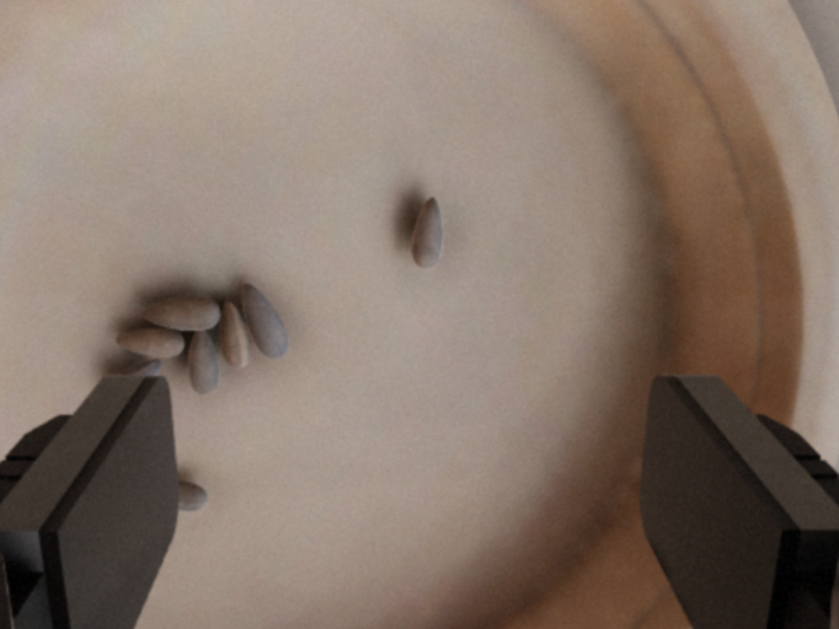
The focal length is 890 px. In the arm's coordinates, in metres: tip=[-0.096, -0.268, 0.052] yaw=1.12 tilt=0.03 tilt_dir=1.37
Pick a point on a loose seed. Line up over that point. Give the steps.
Loose seed: pixel (422, 238)
Spot straight below the gripper: (392, 289)
Offset right in the picture ~ 0.006 m
Offset up in the picture ~ 0.011 m
Picture right, in the arm's axes = (cos(yaw), sin(yaw)) = (cos(1.12), sin(1.12)) = (0.436, 0.900)
Picture up, in the arm's axes = (-sin(yaw), cos(yaw)) = (-0.900, 0.436)
Move = offset right * picture right + offset up * picture up = 0.006 * (0.436, 0.900) + 0.011 * (-0.900, 0.436) = (-0.007, 0.010) m
Goal = tip + move = (-0.096, -0.268) + (-0.007, 0.010) = (-0.103, -0.258) m
Length of the move = sqrt((-0.007)**2 + 0.010**2) = 0.012 m
Already lined up (within 0.02 m)? 0.012 < 0.02, so yes
